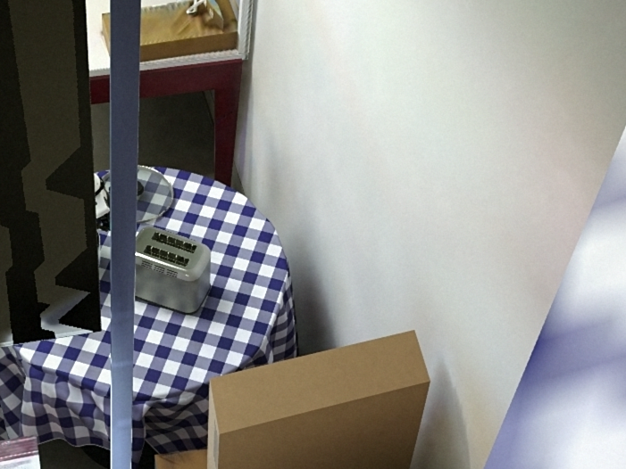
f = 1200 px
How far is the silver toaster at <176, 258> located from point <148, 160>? Around 1.67 meters.
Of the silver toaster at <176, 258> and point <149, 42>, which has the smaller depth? The silver toaster at <176, 258>.
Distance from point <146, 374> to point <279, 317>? Around 0.49 meters.
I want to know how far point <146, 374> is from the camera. Around 3.38 meters.
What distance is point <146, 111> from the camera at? Around 5.24 meters.
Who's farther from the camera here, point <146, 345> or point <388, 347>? Point <146, 345>.
